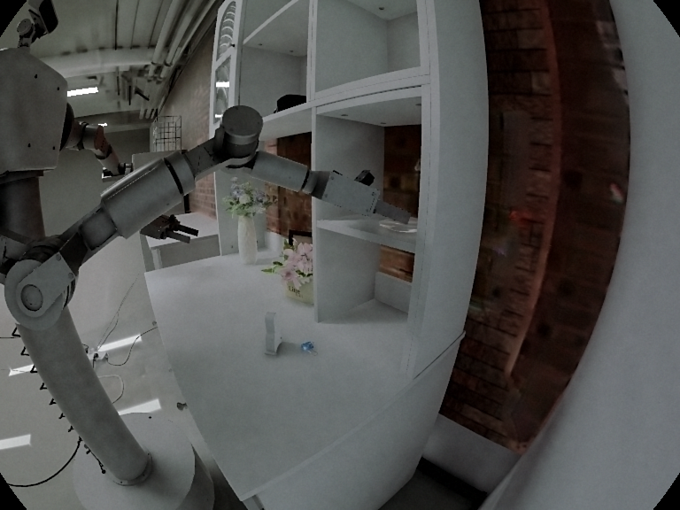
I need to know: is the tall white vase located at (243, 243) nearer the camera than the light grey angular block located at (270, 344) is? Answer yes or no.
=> No
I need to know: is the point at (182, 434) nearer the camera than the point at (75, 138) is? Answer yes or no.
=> No
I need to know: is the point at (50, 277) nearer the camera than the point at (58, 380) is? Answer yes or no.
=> Yes
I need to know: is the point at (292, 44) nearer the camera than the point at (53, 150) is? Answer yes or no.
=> No
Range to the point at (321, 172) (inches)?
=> In camera coordinates, the point at (321, 172) has a depth of 16.8 inches.
